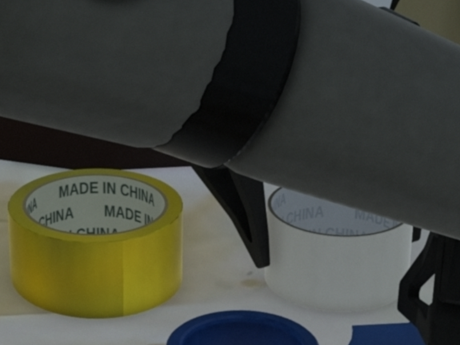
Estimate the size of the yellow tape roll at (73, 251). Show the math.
Real size ≈ 9.4 cm
Edges: (9, 243), (182, 243)
Apparent size = 182 - 9 = 173 px
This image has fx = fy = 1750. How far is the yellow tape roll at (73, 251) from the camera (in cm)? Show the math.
Depth = focal length × real size / apparent size = 1750 × 9.4 / 173 = 95.1 cm
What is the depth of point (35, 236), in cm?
93.1
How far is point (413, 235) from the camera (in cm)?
98.5
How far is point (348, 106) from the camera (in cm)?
49.8
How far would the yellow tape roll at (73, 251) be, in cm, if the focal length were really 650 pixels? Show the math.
Depth = focal length × real size / apparent size = 650 × 9.4 / 173 = 35.3 cm
